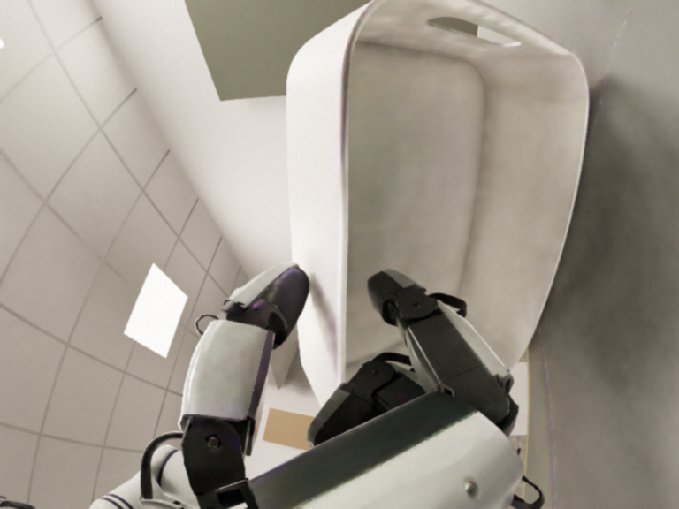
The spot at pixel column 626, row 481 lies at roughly 9.8 cm from the camera.
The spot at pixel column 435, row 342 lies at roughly 11.5 cm from the camera.
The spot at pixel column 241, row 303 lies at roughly 12.8 cm from the camera.
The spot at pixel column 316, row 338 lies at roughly 18.4 cm from the camera.
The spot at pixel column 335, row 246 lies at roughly 12.9 cm from the camera.
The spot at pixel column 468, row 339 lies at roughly 11.2 cm from the camera.
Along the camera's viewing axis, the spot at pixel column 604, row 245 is 17.1 cm out.
